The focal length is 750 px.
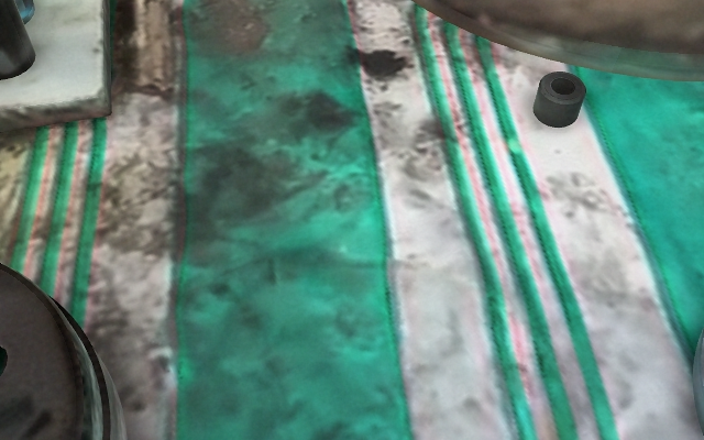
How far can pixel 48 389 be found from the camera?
0.672ft

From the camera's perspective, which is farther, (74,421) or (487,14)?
(487,14)

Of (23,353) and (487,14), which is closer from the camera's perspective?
(23,353)

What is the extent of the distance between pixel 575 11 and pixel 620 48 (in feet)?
0.08

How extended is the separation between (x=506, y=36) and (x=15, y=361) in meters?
0.24

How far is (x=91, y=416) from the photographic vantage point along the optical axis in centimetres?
20.5

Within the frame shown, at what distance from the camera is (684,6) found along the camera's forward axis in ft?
1.02

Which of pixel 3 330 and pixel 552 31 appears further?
pixel 552 31

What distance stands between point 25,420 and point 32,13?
20.3 cm

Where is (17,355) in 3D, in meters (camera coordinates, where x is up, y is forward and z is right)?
(-0.038, 0.211, -0.094)

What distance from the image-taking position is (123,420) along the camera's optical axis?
235 mm

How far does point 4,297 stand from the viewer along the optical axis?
0.727 ft

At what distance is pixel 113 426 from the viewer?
0.719 feet

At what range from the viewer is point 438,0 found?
0.35 metres

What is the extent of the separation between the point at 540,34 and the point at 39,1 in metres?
0.22

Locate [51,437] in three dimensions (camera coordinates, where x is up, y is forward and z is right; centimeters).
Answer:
(-5.7, 19.7, -7.9)

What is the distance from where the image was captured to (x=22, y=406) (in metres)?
0.20

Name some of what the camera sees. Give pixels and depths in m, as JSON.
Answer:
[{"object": "roller weight", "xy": [558, 103], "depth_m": 0.299}]
